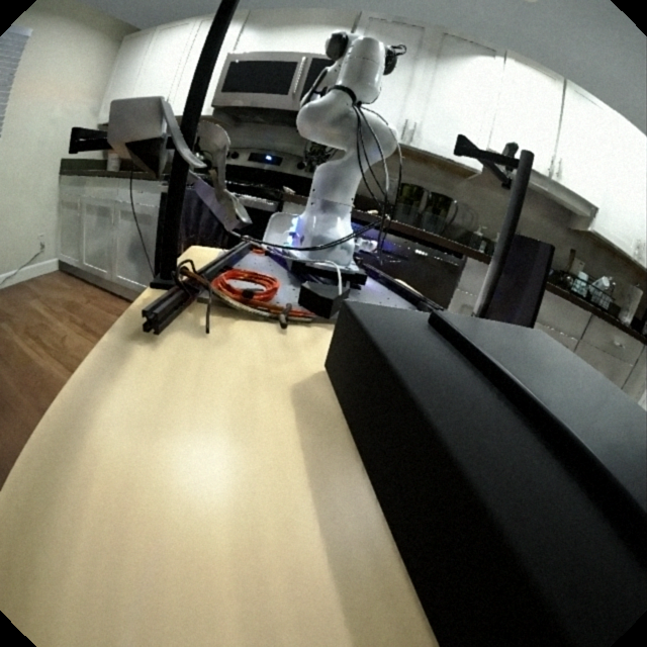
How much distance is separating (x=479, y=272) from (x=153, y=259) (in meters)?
1.863

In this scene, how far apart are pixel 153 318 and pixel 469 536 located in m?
0.360

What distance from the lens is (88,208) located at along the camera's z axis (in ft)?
5.418

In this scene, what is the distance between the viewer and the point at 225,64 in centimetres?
133.1

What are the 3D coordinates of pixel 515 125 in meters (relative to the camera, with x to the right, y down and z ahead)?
(1.099, -1.134, 1.193)

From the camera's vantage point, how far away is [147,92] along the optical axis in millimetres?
1545

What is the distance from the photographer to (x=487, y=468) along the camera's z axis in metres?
0.129

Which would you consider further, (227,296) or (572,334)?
(572,334)

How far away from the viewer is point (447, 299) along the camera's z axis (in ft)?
4.421

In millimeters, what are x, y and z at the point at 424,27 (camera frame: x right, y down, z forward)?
(601, -1766, 1074)

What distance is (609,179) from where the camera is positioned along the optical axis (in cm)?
109.6

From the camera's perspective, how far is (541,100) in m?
1.073

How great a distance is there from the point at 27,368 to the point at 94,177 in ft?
4.725

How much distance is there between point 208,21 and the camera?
49.71 inches

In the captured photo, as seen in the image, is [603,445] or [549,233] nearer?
[603,445]

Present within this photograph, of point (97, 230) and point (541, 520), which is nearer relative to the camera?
point (541, 520)

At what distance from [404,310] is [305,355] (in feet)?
0.455
